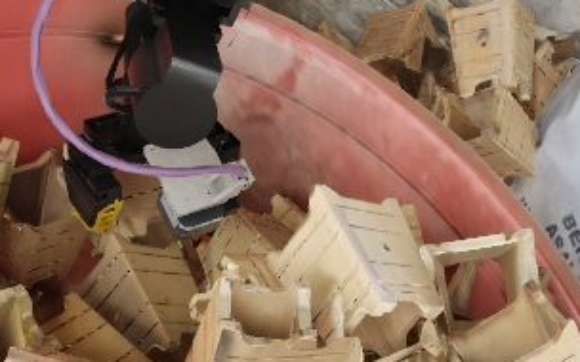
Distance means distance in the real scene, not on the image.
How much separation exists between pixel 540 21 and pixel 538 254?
47.6cm

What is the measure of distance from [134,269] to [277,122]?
0.707 feet

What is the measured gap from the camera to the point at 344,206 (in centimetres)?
62.8

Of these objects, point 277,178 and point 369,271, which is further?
point 277,178

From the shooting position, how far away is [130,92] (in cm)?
58.3

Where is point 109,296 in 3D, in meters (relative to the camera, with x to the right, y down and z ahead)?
(-0.151, 0.097, 0.724)

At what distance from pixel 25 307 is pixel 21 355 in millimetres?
91

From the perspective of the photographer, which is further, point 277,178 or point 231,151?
point 277,178

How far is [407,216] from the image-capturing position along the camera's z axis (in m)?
0.749

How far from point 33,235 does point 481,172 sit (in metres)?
0.404

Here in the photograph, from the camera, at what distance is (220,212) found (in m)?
0.676

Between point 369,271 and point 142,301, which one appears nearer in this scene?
point 369,271

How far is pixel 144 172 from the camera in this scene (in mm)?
582

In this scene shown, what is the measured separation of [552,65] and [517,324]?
53.6 centimetres

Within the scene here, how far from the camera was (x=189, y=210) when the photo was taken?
2.158 ft

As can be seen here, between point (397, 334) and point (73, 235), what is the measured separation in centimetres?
30.7

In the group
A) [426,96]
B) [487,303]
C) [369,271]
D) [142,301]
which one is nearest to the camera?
[369,271]

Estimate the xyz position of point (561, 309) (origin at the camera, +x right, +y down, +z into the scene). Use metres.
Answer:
(0.236, 0.112, 0.767)

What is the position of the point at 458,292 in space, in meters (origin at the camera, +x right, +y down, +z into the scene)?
(0.156, 0.103, 0.811)

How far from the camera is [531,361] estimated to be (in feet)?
1.770

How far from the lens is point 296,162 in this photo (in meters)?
0.865

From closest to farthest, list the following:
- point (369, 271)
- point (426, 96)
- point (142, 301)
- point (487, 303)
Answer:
point (369, 271), point (142, 301), point (487, 303), point (426, 96)

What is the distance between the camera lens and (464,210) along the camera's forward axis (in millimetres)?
822
